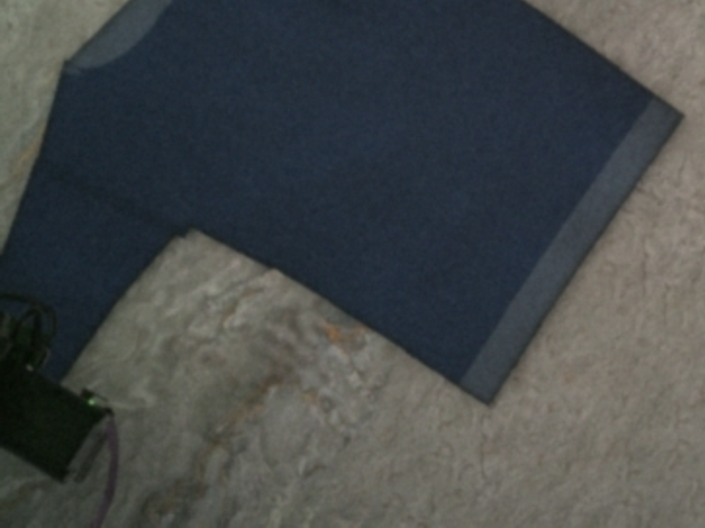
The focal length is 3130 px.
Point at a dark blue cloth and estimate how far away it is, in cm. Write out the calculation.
Pixel: (385, 162)
Edges: (78, 48), (526, 348)
Apparent span = sqrt((526 - 78)**2 + (348 - 48)**2) = 539 px
Real span ~ 40.3 cm
Distance from the camera = focal length * real span / apparent span = 3130 * 40.3 / 539 = 234.0 cm
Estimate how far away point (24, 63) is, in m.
2.339
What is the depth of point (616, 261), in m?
2.366
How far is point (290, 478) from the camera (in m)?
2.319
